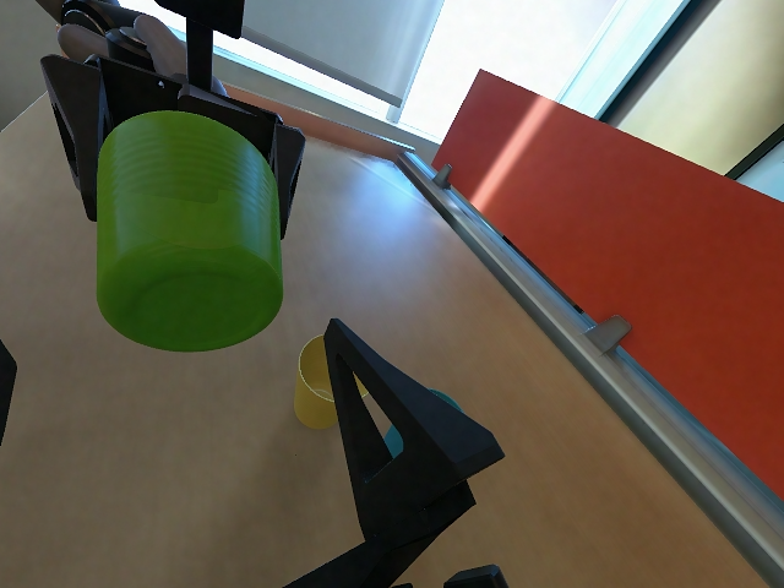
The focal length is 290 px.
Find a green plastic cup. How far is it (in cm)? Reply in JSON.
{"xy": [214, 199], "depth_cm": 10.3}
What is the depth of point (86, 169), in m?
0.120
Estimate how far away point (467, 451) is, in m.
0.072
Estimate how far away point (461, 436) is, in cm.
7.6
